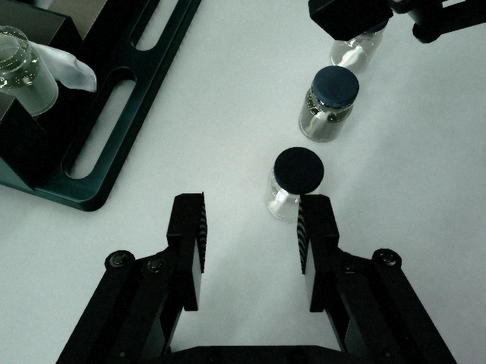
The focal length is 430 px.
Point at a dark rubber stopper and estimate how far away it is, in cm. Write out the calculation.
Position in the image: (301, 164)
Edges: (273, 171), (324, 171)
Span in pixels = 324 - 273 = 51 px
Actual span ≈ 1.9 cm
Depth = focal length · actual span / span in pixels = 430 · 1.9 / 51 = 16.0 cm
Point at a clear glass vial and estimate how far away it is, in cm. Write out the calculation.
Position in the image: (316, 127)
Edges: (302, 106), (345, 122)
Span in pixels = √((345 - 302)² + (122 - 106)²) = 46 px
Actual span ≈ 2.1 cm
Depth = focal length · actual span / span in pixels = 430 · 2.1 / 46 = 19.6 cm
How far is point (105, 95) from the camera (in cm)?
20.3
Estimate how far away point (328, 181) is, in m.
0.195
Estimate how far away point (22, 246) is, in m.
0.177
